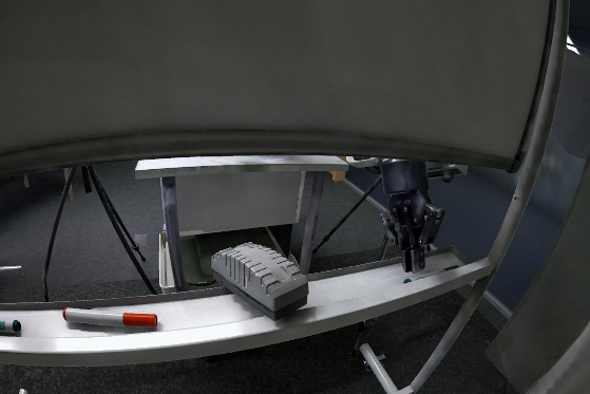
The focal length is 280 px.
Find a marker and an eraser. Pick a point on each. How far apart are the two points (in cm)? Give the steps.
Marker: at (15, 327), depth ≈ 20.5 cm
Eraser: at (250, 275), depth ≈ 31.6 cm
Difference across the image ≈ 32.1 cm
Depth difference = 31.6 − 20.5 = 11.1 cm
Straight-line distance = √(difference across the image² + depth difference²) = √(32.1² + 11.1²) = 34.0 cm
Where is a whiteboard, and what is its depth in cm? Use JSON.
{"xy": [127, 59], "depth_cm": 14.3}
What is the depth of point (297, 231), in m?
1.863
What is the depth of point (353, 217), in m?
2.166
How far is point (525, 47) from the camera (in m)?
0.260
